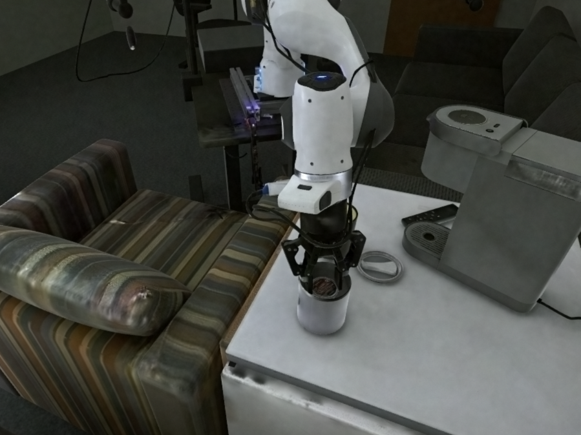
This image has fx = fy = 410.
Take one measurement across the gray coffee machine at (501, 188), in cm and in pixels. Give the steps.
Real size ≈ 34.7 cm
Edges: (501, 112), (501, 303)
Size in the image = 303 - 112 = 191 px
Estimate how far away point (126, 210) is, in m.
1.469
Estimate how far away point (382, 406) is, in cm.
62.9
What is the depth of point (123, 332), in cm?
79.6
